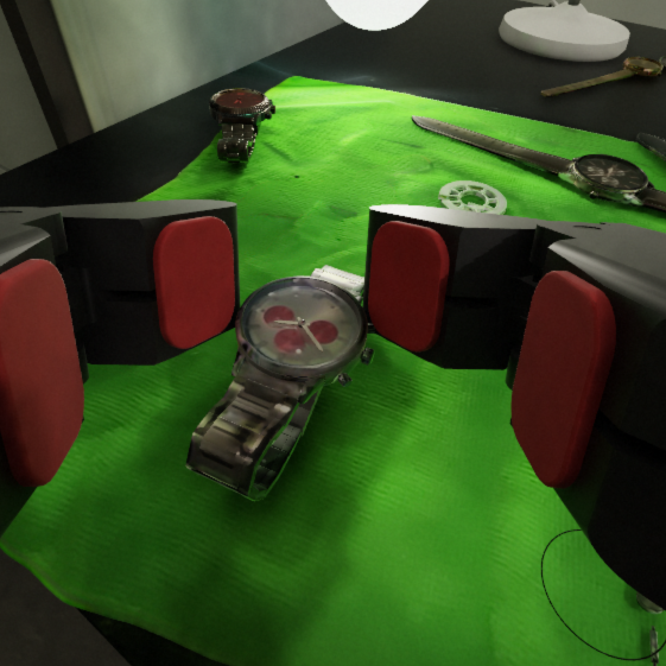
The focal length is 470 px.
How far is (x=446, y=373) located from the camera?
0.188 meters

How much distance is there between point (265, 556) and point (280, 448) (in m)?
0.032

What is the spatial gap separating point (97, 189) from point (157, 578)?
21.9 centimetres

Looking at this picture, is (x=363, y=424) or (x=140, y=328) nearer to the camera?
(x=140, y=328)

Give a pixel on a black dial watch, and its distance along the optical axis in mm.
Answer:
(659, 147), 318 mm

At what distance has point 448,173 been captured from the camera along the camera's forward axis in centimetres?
29.3

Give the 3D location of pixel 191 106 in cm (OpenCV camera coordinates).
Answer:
(-10.3, -16.5, 34.3)

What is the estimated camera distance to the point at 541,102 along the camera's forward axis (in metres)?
0.377

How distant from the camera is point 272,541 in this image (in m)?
0.140

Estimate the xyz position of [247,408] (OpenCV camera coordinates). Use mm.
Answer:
(-25, 22, 133)

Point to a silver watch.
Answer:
(321, 321)

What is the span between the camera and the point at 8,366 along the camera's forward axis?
0.063 metres

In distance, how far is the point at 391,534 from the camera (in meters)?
0.144

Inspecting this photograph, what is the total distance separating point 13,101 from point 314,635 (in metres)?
0.461

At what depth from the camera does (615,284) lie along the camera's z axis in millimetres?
69

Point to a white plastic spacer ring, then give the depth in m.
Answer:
(477, 190), 0.275 m

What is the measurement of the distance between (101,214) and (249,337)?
0.052 meters

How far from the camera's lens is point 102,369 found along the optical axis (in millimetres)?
179

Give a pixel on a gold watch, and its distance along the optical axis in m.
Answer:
(646, 69), 0.416 m

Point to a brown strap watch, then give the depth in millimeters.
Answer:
(603, 178), 280 millimeters

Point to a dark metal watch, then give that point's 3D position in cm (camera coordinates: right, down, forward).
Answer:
(234, 120), at (-6.2, -13.2, 29.4)

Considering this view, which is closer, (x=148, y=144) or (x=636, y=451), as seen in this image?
(x=636, y=451)

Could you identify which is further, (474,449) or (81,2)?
(81,2)
